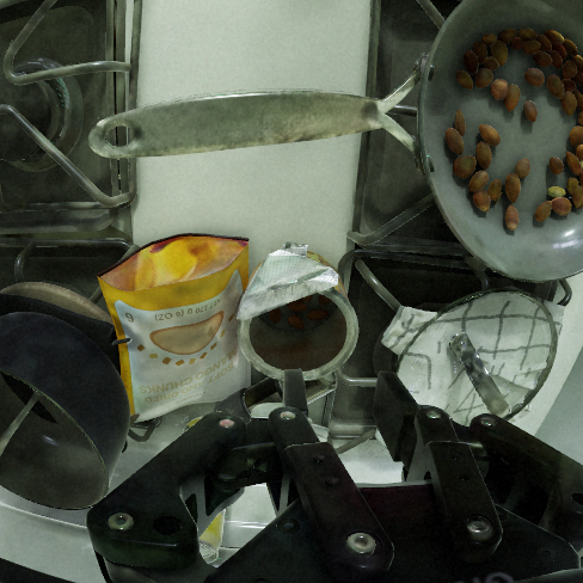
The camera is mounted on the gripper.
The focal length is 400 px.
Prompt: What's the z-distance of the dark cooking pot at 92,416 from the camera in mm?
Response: 235 mm.

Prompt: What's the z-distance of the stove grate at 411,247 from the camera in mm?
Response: 309 mm.

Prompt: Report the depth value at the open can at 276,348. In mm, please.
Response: 324 mm.

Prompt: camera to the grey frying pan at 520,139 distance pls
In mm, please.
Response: 239 mm.

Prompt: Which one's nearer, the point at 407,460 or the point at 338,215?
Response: The point at 407,460.

